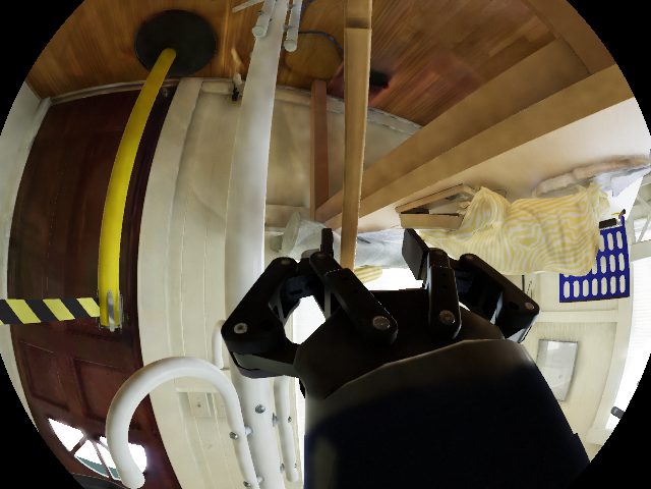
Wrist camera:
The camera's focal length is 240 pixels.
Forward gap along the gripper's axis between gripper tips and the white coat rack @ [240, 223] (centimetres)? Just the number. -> 2.8
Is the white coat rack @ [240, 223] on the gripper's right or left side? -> left
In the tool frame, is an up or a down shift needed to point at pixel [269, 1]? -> up
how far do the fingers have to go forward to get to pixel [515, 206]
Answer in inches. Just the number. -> 3.7
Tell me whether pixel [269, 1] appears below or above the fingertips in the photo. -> above
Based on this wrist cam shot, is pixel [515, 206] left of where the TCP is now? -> no
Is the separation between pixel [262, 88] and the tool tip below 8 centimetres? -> no
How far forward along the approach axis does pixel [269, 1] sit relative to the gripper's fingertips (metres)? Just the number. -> 0.215
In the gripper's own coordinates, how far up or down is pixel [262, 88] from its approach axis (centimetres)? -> 13.2 up
